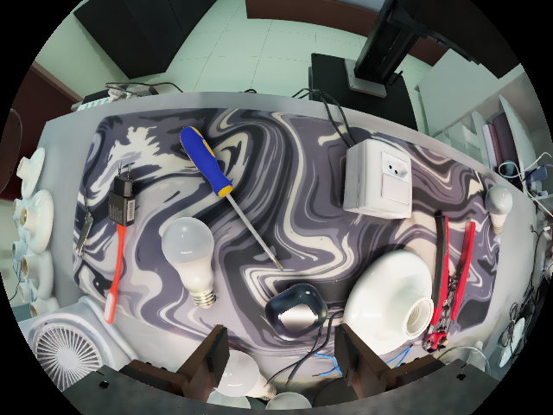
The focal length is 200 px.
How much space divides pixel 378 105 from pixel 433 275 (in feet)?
2.263

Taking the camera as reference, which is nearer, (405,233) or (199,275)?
(199,275)

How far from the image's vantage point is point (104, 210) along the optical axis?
0.668 ft

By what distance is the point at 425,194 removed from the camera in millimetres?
213

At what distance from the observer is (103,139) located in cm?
21.7

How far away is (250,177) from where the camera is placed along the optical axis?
21.1 centimetres

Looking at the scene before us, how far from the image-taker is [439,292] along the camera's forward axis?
0.182 meters

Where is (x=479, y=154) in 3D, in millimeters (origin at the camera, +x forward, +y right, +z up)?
(763, 1351, 354)

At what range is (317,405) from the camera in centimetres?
14.5

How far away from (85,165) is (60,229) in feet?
0.463

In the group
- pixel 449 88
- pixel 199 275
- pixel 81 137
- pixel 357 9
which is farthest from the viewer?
pixel 357 9

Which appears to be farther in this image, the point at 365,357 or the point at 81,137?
the point at 81,137

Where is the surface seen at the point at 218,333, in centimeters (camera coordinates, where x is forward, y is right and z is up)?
(9.8, -3.5, -7.6)

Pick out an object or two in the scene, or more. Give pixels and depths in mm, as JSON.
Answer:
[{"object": "black usb charger", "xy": [123, 218], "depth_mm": 180}]

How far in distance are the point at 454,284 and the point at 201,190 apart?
0.370 meters

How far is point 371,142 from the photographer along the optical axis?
164mm

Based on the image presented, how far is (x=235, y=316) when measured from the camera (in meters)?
0.195

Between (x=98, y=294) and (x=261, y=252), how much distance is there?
0.898 ft
